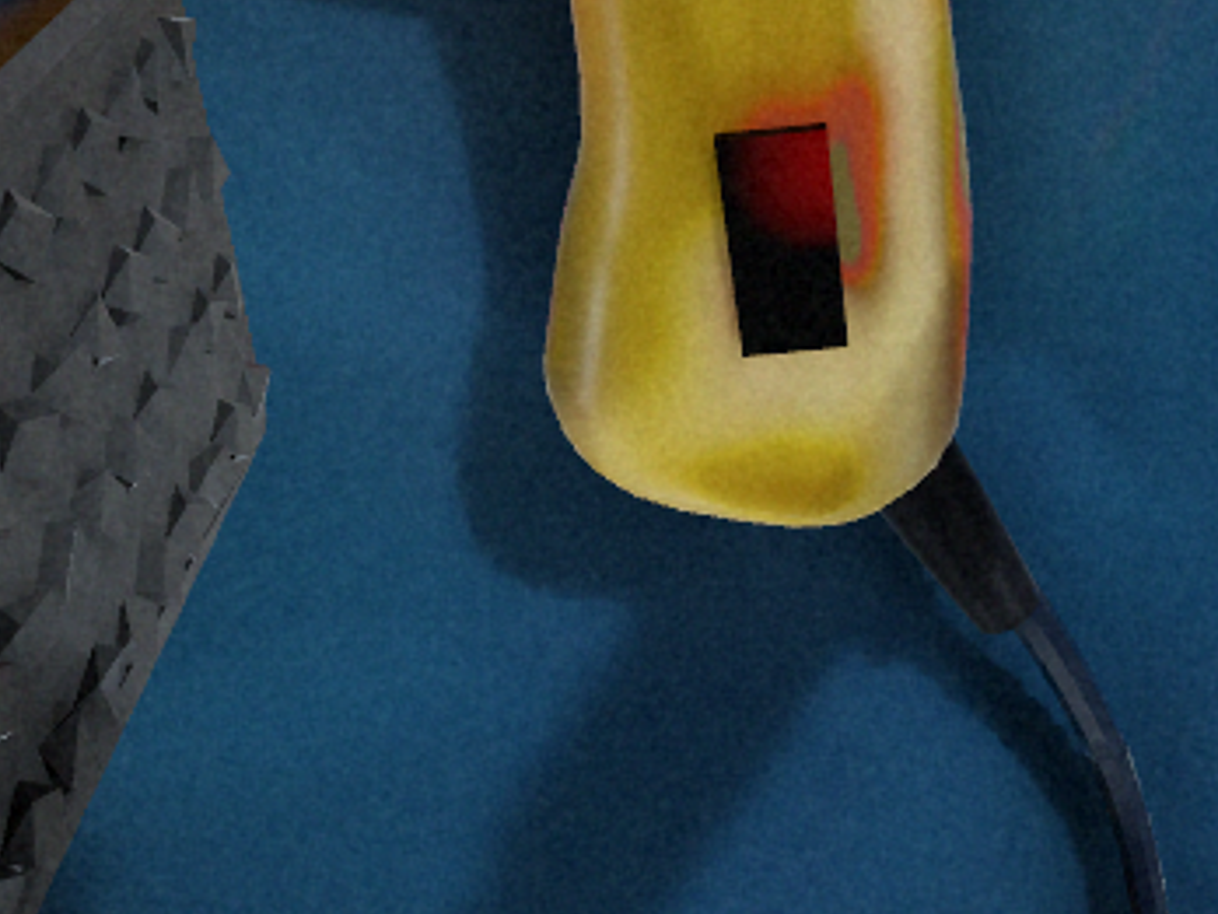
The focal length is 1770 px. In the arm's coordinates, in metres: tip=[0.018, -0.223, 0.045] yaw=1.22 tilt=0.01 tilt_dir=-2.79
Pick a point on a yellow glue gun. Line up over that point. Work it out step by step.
Yellow glue gun: at (740, 204)
Where the gripper would land: (787, 49)
Gap right in the picture ~ -0.003 m
Gap up in the picture ~ -0.010 m
Picture right, in the arm's axes = (cos(yaw), sin(yaw)) = (cos(1.22), sin(1.22)) = (0.344, 0.939)
Picture up, in the arm's axes = (-sin(yaw), cos(yaw)) = (-0.939, 0.344)
Move = gap right * picture right + gap up * picture up = -0.003 * (0.344, 0.939) + (-0.010) * (-0.939, 0.344) = (0.008, -0.006) m
Target = tip + move = (0.018, -0.223) + (0.008, -0.006) = (0.026, -0.229) m
Distance to move = sqrt(0.008**2 + (-0.006)**2) = 0.010 m
Lined up before moving (within 0.02 m)? 0.010 < 0.02, so yes
